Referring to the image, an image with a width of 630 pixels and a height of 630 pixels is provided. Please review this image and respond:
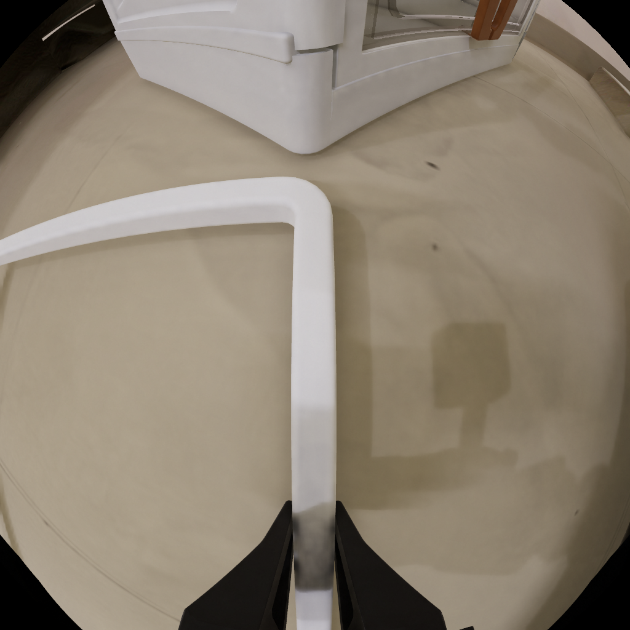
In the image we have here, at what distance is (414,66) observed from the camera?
0.479 feet

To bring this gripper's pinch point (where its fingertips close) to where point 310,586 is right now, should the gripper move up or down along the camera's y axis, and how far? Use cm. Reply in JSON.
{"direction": "down", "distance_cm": 3.0}

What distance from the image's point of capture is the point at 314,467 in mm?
94

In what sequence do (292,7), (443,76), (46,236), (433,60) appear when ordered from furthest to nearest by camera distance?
1. (443,76)
2. (433,60)
3. (46,236)
4. (292,7)

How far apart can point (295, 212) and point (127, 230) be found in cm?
10.4

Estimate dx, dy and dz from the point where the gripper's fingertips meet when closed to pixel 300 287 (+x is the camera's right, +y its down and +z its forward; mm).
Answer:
(-5, -100, 5)

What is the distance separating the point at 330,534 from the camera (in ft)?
0.285

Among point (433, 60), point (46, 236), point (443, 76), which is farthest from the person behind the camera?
point (443, 76)

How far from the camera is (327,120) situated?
145 millimetres

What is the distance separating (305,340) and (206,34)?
20.1cm

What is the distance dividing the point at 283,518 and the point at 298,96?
8.04 inches

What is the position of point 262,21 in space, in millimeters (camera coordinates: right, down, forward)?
(-25, -142, 77)

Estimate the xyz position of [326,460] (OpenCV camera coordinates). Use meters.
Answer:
(0.004, 0.055, 0.095)

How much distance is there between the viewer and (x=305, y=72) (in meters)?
0.104

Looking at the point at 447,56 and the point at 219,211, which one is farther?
the point at 447,56

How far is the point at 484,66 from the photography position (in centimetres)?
21.2

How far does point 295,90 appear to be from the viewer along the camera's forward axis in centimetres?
11.6

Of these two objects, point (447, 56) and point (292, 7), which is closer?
point (292, 7)

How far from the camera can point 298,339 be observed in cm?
10.6

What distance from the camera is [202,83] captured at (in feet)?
0.530

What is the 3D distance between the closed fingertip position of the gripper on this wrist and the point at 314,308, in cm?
9.2

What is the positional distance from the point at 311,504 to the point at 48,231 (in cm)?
22.9

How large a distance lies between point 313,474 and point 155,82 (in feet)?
1.386

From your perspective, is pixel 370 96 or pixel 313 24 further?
pixel 370 96

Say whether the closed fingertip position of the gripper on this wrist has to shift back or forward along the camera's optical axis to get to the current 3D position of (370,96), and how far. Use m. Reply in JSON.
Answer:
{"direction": "forward", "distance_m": 0.045}

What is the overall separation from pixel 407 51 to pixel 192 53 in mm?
161

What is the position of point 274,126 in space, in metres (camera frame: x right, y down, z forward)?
(-0.027, -0.127, 0.155)
